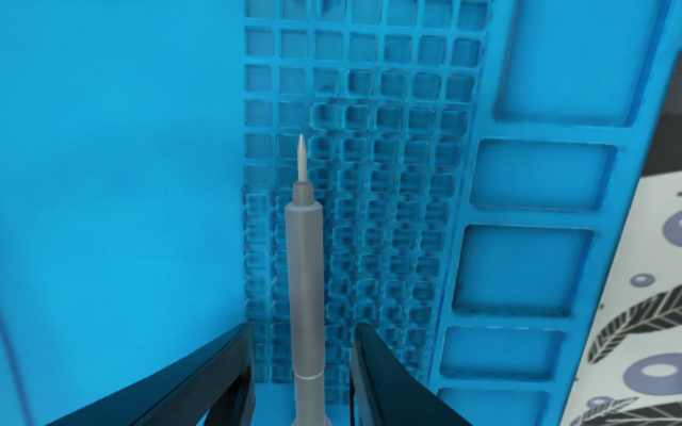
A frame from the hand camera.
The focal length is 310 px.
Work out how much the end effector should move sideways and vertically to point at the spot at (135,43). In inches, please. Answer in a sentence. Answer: The move is 1.5 in left and 3.2 in up.
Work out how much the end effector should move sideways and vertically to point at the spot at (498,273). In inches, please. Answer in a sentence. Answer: The move is 2.4 in right and 0.7 in up.
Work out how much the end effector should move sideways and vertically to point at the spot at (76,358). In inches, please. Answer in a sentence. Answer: The move is 3.0 in left and 0.5 in down.
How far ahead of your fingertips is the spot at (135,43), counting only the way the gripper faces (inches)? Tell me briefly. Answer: Approx. 0.4 in.
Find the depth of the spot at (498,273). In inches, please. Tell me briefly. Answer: Roughly 3.8 in.
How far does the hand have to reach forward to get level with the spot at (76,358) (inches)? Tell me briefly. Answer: 0.3 in forward.
